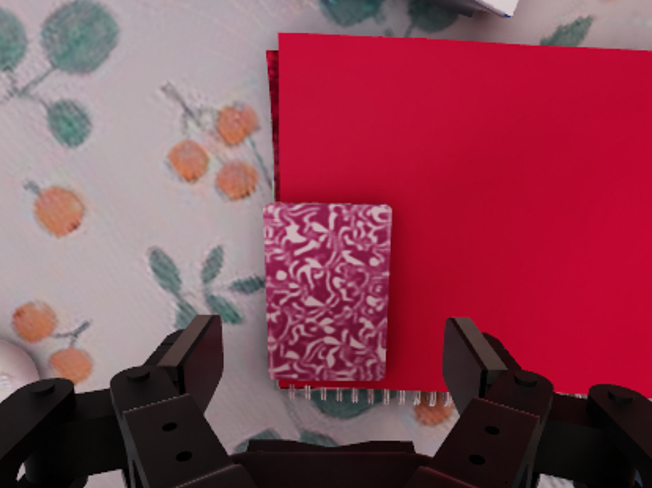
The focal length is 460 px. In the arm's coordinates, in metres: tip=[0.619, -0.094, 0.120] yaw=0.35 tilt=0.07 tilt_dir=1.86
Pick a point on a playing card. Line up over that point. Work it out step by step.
Playing card: at (318, 321)
Going straight down, the gripper lands at: (333, 291)
Offset right in the picture: about -0.007 m
Offset up in the picture: about -0.016 m
Picture right, in the arm's axes = (cos(yaw), sin(yaw)) = (cos(0.35), sin(0.35)) = (0.939, 0.343)
Picture up, in the arm's axes = (-sin(yaw), cos(yaw)) = (-0.343, 0.939)
Move = offset right * picture right + offset up * picture up = -0.007 * (0.939, 0.343) + (-0.016) * (-0.343, 0.939) = (-0.001, -0.017) m
New position = tip + move = (0.619, -0.094) + (-0.001, -0.017) = (0.618, -0.111) m
Length of the move = sqrt((-0.001)^2 + (-0.017)^2) = 0.017 m
Lined up before the move (within 0.02 m)? 0.017 < 0.02, so yes
